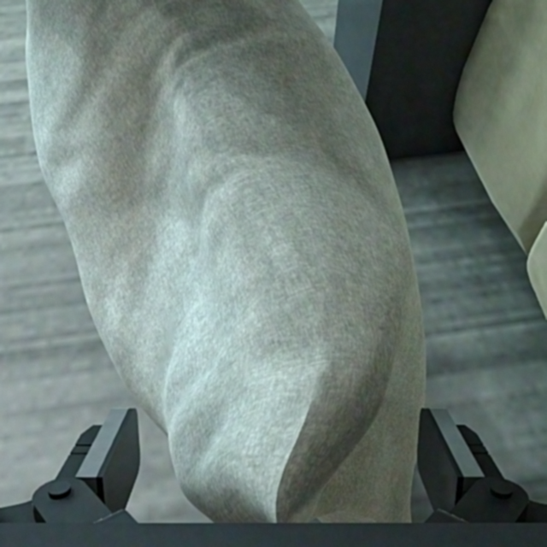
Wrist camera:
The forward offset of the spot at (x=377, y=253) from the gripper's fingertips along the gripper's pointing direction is 2.9 centimeters.
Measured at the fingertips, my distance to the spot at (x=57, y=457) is 39.9 centimeters.
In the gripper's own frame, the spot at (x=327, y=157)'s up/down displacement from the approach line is 7.6 centimeters up.
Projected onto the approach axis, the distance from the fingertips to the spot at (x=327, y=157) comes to 7.4 centimeters.
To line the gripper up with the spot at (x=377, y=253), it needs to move 3.4 centimeters to the right.
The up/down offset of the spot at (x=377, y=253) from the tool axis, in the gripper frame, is 4.8 centimeters up.
